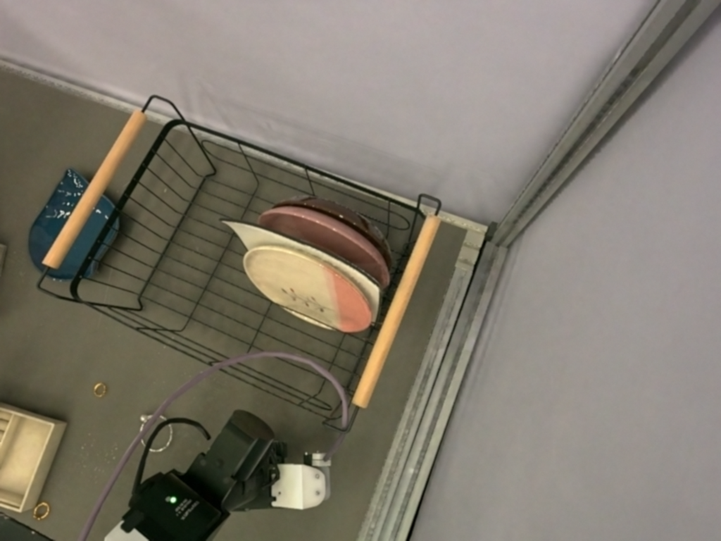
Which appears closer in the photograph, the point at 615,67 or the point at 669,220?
the point at 669,220

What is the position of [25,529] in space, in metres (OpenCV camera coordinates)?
(-0.524, 0.405, 0.687)

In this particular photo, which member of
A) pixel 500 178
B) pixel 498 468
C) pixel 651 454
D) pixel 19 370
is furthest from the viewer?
pixel 19 370

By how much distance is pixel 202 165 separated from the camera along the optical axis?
82.6 centimetres

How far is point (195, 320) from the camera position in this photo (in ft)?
2.373

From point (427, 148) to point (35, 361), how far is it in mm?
745

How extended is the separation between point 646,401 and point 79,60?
3.308 feet

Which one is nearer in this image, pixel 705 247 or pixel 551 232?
pixel 705 247

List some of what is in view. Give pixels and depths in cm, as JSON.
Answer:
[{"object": "black wire rack", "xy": [372, 363], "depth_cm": 52.1}]

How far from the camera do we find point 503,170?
0.620 metres

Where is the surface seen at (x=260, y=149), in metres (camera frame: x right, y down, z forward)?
(-0.149, -0.180, 0.655)

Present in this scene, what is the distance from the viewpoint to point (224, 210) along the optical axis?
31.55 inches

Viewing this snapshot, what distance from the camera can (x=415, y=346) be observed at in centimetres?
72.1

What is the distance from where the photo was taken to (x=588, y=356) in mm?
315

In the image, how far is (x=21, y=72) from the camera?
930 millimetres

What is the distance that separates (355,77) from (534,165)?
10.21 inches

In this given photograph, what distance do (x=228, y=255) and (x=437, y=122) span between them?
427 mm

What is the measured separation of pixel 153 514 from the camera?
40.8cm
